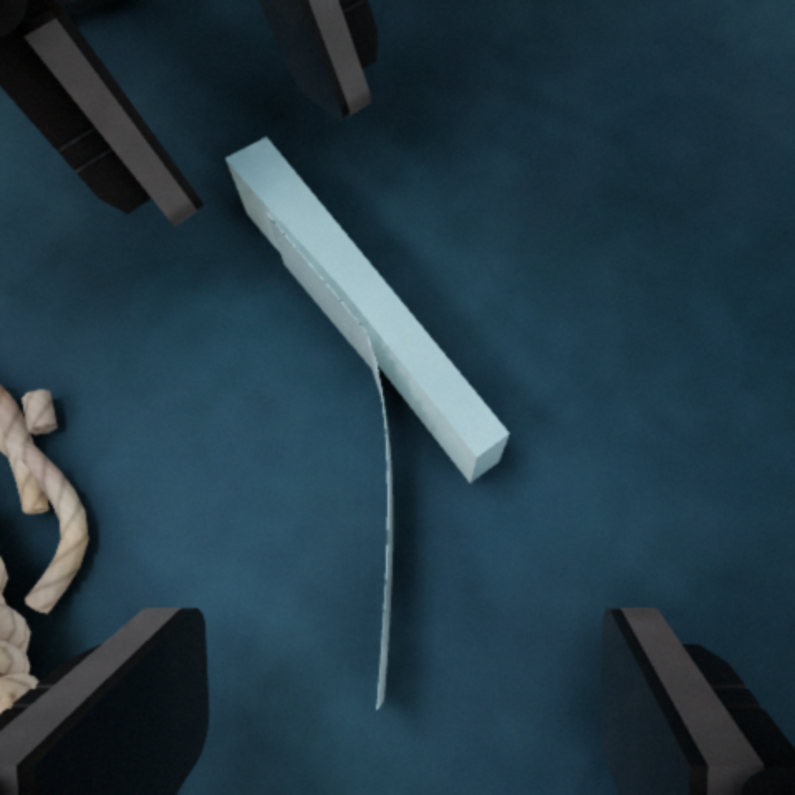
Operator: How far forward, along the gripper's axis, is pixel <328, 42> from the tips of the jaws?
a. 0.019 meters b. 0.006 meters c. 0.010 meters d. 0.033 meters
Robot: d
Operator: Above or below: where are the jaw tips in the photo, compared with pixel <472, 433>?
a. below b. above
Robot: a
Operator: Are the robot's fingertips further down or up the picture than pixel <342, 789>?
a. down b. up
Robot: b
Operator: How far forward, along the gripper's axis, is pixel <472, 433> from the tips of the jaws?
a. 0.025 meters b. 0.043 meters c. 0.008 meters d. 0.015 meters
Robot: a
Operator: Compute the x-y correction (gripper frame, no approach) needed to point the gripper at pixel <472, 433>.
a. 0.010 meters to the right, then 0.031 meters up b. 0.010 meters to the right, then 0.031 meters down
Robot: a
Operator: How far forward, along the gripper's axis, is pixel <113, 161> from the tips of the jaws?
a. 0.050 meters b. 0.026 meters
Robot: b
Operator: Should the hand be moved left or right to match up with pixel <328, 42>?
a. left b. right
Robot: a
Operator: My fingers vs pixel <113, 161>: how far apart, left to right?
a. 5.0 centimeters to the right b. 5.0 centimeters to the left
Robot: b
